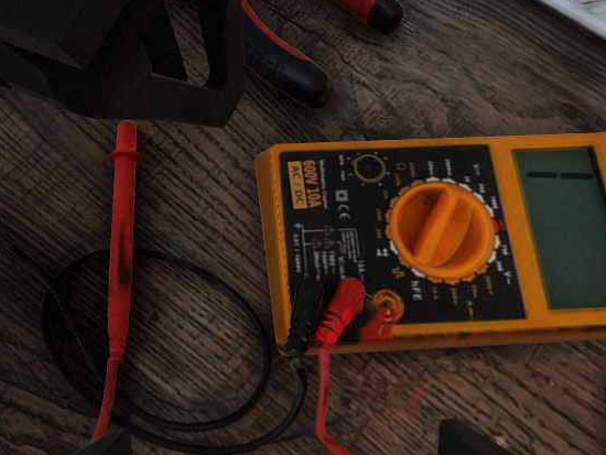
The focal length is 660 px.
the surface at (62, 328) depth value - 23 cm.
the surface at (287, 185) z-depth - 22 cm.
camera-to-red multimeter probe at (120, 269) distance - 22 cm.
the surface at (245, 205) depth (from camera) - 25 cm.
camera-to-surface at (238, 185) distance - 25 cm.
